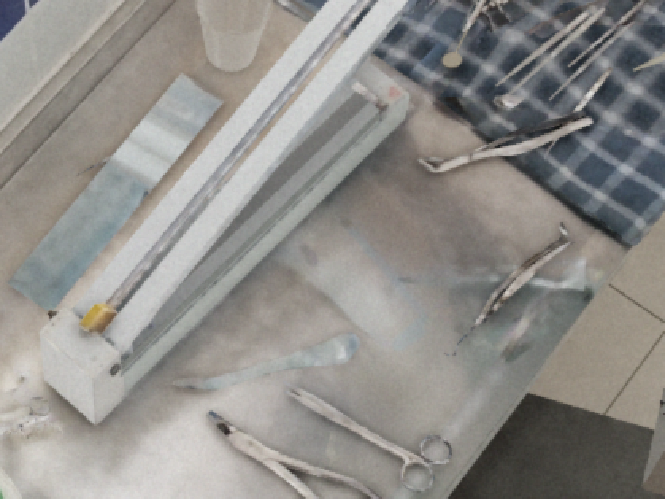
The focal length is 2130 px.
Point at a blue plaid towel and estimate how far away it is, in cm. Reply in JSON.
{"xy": [613, 156], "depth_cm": 199.4}
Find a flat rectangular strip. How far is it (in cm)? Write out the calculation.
Location: (42, 278)
Endpoints: (28, 298), (202, 85)
Size in the image = sqrt((202 - 28)^2 + (298 - 85)^2) = 275 px
Physical size ≈ 26.6 cm
Depth = focal length * physical size / size in the image = 2130 * 26.6 / 275 = 206.0 cm
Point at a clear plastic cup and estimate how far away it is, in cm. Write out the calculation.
Location: (232, 32)
Endpoints: (195, 5), (262, 31)
Size in the image = sqrt((262 - 195)^2 + (31 - 5)^2) = 72 px
Physical size ≈ 6.6 cm
Depth = focal length * physical size / size in the image = 2130 * 6.6 / 72 = 195.2 cm
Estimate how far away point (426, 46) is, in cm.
203.9
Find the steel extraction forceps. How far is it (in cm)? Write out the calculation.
Location: (567, 127)
Endpoints: (427, 168), (591, 119)
Size in the image = sqrt((591 - 427)^2 + (168 - 119)^2) = 171 px
Physical size ≈ 16.4 cm
Depth = focal length * physical size / size in the image = 2130 * 16.4 / 171 = 204.3 cm
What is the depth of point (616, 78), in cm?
203.3
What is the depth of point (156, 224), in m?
1.783
